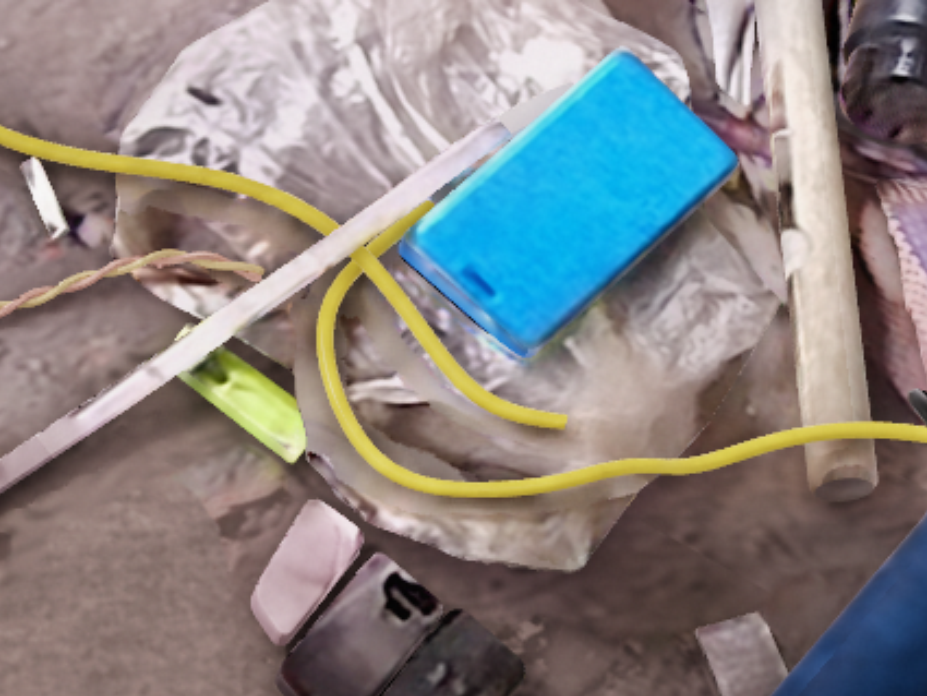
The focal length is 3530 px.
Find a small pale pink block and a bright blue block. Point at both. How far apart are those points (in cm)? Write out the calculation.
Small pale pink block: at (284, 579), depth ≈ 143.0 cm
Bright blue block: at (546, 190), depth ≈ 152.7 cm
Difference across the image ≈ 19.3 cm
Depth difference = 152.7 - 143.0 = 9.7 cm
Total distance = √(difference across the image² + depth difference²) = √(19.3² + 9.7²) = 21.6 cm
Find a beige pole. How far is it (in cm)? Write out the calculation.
Location: (808, 81)
Edges: (778, 214), (845, 206)
Size in pixels = √((845 - 778)² + (214 - 206)²) = 67 px
True size ≈ 3.0 cm
Depth = focal length · true size / size in pixels = 3530 · 3.0 / 67 = 158.1 cm
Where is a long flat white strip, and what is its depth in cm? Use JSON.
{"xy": [107, 409], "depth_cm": 144.4}
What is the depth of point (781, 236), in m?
1.560
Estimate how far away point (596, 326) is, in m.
1.519
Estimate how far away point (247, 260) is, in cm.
149.8
